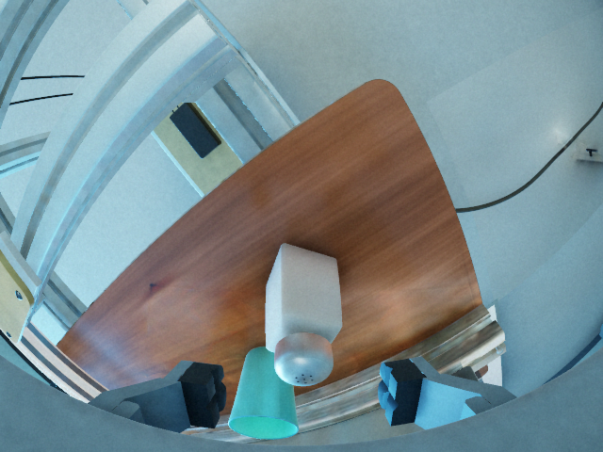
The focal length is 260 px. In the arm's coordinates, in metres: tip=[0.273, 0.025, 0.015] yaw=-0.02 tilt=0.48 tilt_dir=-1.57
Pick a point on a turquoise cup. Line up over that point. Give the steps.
Turquoise cup: pixel (254, 403)
Spot straight below the gripper: (300, 323)
Offset right in the picture ≈ -0.031 m
Offset up in the picture ≈ -0.081 m
Picture right, in the arm's axes = (cos(yaw), sin(yaw)) = (cos(-0.02), sin(-0.02)) = (1.000, -0.020)
Picture up, in the arm's axes = (-sin(yaw), cos(yaw)) = (0.020, 1.000)
Move = offset right × picture right + offset up × picture up = -0.031 × (1.000, -0.020) + (-0.081) × (0.020, 1.000) = (-0.033, -0.080) m
Goal = tip + move = (0.273, 0.025) + (-0.033, -0.080) = (0.240, -0.055) m
Distance to move = √((-0.033)² + (-0.080)²) = 0.087 m
Lined up before the move (within 0.02 m)? 0.087 ≥ 0.02, so no
